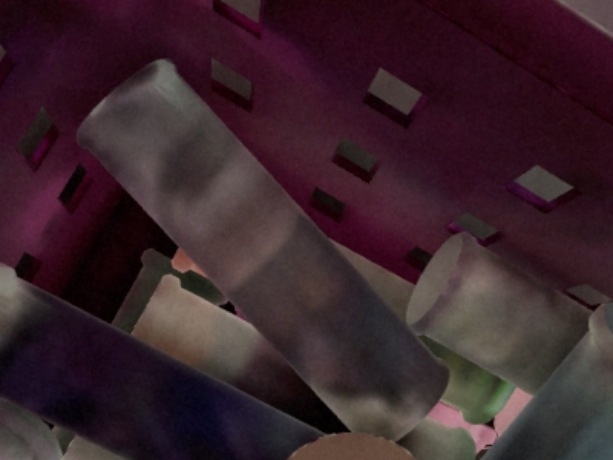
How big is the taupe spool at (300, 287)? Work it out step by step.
Actual size ≈ 5.7 cm
Endpoints: (114, 90), (424, 418)
Size in pixels = √((424 − 114)² + (418 − 90)²) = 451 px
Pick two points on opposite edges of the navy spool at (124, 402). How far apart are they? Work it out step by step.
Actual size ≈ 1.4 cm
Endpoints: (101, 447), (154, 346)
Size in pixels = √((154 − 101)² + (447 − 346)²) = 114 px
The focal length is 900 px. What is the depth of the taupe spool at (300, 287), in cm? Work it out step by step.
Depth = focal length × actual size / size in pixels = 900 × 5.7 / 451 = 11.4 cm
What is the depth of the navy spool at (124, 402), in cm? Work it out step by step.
Depth = focal length × actual size / size in pixels = 900 × 1.4 / 114 = 11.1 cm
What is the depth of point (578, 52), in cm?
8.6
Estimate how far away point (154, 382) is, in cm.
11.4
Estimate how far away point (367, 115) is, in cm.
11.1
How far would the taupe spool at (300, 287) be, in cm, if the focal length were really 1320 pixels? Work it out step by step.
Depth = focal length × actual size / size in pixels = 1320 × 5.7 / 451 = 16.7 cm
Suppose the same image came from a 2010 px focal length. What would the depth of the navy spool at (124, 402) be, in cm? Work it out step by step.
Depth = focal length × actual size / size in pixels = 2010 × 1.4 / 114 = 24.7 cm
